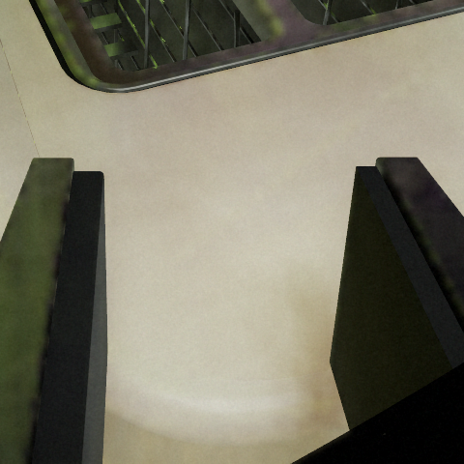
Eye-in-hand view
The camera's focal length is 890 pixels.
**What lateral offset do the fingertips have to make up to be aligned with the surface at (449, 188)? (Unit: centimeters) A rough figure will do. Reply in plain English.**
Seen from the wrist camera, the surface at (449, 188) is offset from the fingertips by 4 cm to the right.

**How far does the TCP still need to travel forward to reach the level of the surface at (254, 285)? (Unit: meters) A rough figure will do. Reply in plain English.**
The fingertips would come level with the surface at (254, 285) after a forward move of 0.02 m.

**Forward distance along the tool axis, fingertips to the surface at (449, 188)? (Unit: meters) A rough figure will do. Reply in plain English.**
Along the tool axis, the surface at (449, 188) sits beyond the tool tip by 0.04 m.

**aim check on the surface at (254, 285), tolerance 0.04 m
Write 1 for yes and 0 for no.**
1

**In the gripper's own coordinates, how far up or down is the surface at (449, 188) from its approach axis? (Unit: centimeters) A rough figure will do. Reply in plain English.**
The TCP, moving up or down in gripper coordinates to center on the surface at (449, 188), needs to go 1 cm down.

